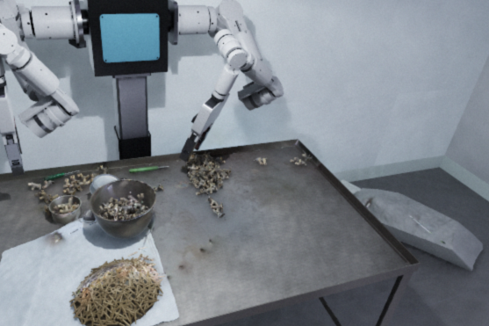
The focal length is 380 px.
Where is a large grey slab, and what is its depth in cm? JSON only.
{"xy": [418, 223], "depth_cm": 208.3}
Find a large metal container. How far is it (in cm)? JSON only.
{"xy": [99, 194], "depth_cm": 121.0}
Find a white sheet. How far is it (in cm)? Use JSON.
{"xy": [37, 315], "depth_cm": 93.3}
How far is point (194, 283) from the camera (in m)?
1.06
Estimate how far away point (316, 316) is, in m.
1.83
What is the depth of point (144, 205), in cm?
127.1
